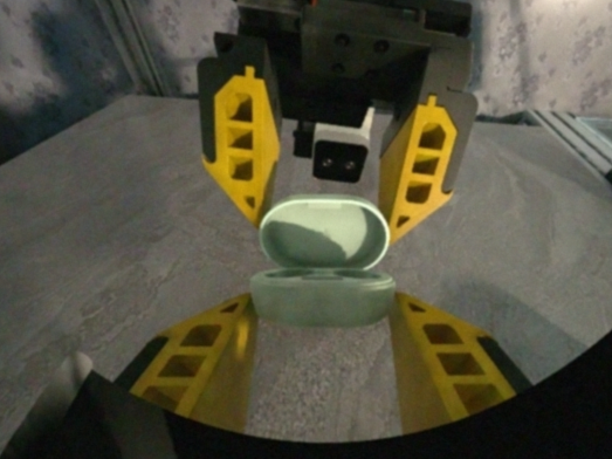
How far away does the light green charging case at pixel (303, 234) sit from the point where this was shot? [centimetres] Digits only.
12.9
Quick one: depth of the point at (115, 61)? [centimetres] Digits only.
50.6
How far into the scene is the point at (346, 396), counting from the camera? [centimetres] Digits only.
14.6
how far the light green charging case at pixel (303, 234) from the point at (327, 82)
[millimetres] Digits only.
80
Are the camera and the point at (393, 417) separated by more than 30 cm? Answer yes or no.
no
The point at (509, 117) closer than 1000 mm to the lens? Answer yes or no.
yes
